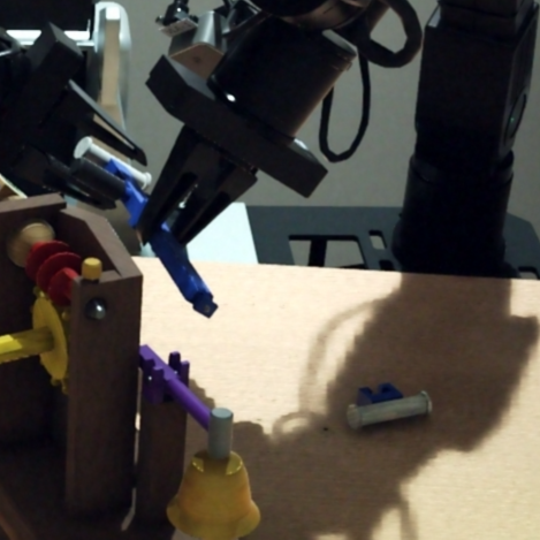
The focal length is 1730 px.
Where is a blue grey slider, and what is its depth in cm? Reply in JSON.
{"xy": [375, 410], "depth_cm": 102.8}
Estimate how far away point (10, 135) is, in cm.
100.5
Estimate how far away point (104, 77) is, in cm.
119.8
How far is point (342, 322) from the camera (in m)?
1.153
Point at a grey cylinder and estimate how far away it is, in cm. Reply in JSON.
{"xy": [222, 442], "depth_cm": 78.5}
